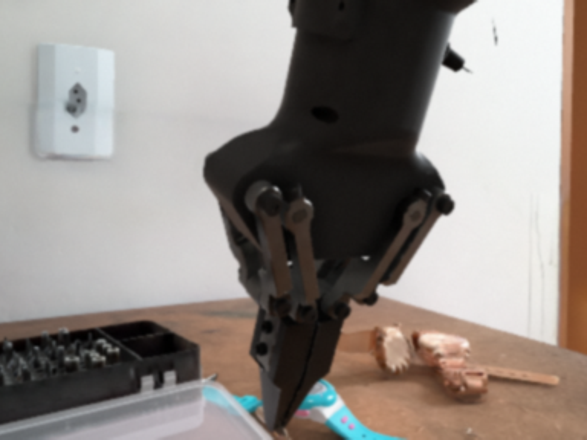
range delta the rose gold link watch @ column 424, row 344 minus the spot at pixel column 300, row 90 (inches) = 10.3
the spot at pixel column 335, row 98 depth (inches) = 6.5
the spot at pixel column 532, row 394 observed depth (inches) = 15.1
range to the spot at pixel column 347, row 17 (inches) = 6.1
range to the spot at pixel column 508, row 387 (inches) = 15.7
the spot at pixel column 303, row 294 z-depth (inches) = 7.3
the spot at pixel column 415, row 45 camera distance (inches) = 6.3
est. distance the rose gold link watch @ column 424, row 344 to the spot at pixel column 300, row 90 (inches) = 12.3
